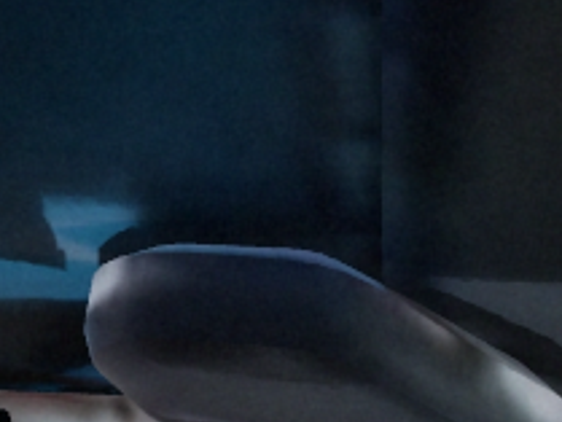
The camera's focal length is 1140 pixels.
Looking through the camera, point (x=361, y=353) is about 117 mm away.
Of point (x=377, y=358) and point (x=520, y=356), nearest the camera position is point (x=377, y=358).
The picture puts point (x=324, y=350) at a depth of 115 mm.
